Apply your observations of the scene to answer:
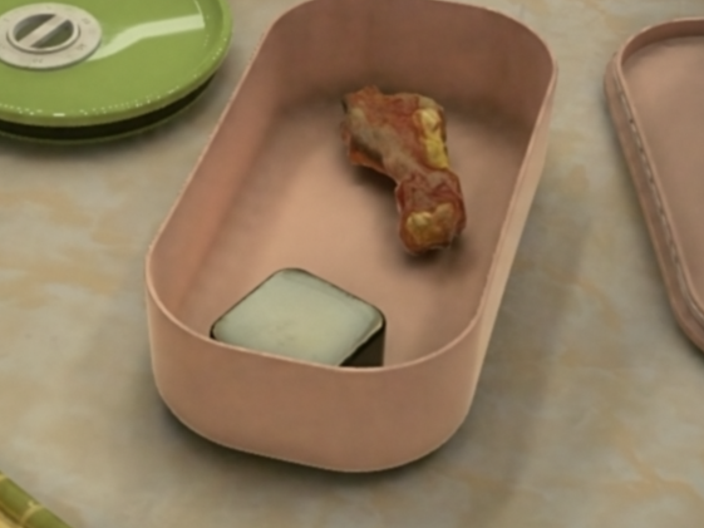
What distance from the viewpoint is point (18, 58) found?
2.147 ft

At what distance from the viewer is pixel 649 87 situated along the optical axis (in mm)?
662

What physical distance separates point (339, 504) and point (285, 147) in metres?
0.17

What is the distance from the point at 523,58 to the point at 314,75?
7.6 cm

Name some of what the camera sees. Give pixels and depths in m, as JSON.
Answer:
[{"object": "meat", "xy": [434, 215], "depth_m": 0.579}]

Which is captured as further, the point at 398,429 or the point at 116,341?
the point at 116,341

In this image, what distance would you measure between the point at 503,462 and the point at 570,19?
0.24 meters

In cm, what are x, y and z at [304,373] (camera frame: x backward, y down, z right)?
(-49.1, 3.0, -1.3)

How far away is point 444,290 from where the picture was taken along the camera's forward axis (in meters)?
0.58

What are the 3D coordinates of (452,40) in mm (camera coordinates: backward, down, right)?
(-636, -78, 35)

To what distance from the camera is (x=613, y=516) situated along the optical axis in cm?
51.3

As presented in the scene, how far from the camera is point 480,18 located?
62.7 cm

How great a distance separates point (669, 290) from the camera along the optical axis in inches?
22.76

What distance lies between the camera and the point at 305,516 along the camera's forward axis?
0.51 metres

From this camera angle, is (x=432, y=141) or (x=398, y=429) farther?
(x=432, y=141)

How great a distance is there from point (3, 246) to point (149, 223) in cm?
5.0

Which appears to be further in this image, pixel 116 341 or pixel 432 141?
pixel 432 141

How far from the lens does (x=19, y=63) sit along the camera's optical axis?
652mm
